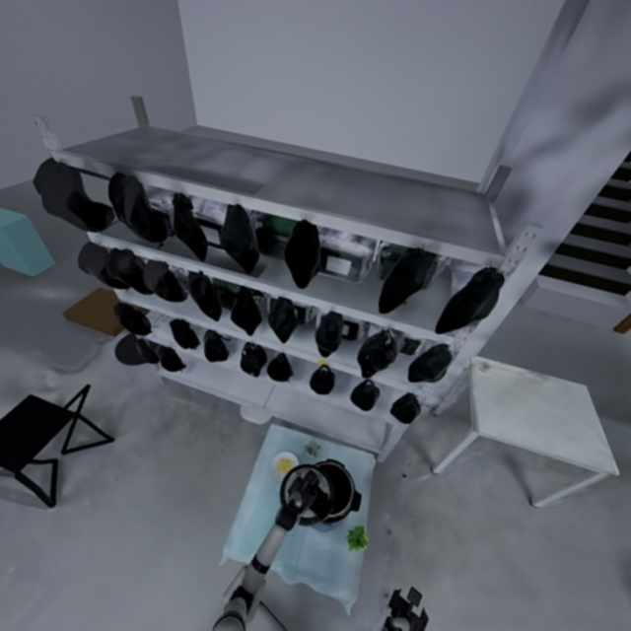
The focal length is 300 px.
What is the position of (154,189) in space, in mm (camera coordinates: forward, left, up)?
(1578, 850, 663)

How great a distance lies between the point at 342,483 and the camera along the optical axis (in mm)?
1491

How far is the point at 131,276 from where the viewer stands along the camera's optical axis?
64.36 inches

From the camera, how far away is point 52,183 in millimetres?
1356

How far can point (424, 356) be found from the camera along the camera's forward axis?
1373mm

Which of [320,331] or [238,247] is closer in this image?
[238,247]

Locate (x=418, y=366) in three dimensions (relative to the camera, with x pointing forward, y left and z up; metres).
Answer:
(1.379, -0.475, -0.234)

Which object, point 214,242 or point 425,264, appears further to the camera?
point 214,242

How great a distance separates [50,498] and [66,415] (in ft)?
1.90

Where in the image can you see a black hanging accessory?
[473,302]

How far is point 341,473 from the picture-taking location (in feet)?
4.78

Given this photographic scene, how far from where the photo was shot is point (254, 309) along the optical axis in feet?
5.01

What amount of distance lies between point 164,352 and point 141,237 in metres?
1.03

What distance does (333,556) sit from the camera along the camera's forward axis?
1372 millimetres

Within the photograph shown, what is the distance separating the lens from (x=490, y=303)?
3.606ft

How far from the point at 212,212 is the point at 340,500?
154.8 centimetres

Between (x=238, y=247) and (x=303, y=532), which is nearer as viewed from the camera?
(x=238, y=247)

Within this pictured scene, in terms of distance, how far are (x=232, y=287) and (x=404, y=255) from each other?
1047mm
